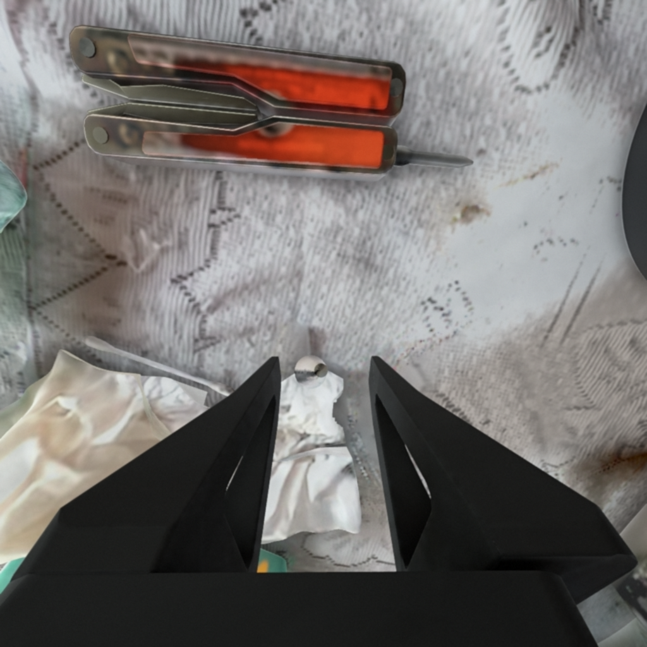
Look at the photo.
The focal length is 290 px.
Tell me the along-axis distance from the gripper's tips to the spot at pixel [639, 126]. Measure in cm. Return JSON.
Answer: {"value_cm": 4.1}
how far to the spot at pixel [646, 125] from the fingertips
Measure in cm. Return JSON.
Answer: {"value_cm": 14.8}
Should you shift left or right to be lined up with the spot at pixel [628, 182]? Return JSON.
Answer: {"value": "right"}
